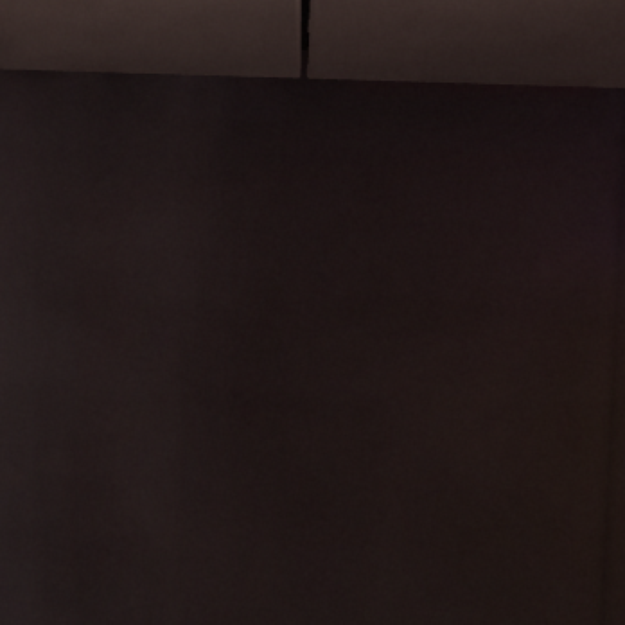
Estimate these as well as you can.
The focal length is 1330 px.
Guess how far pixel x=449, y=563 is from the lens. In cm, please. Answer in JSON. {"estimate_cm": 105.5}
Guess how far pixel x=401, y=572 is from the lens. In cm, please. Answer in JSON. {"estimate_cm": 105.5}
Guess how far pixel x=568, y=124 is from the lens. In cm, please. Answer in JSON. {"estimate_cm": 103.6}
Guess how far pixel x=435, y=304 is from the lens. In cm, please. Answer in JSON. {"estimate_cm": 104.3}
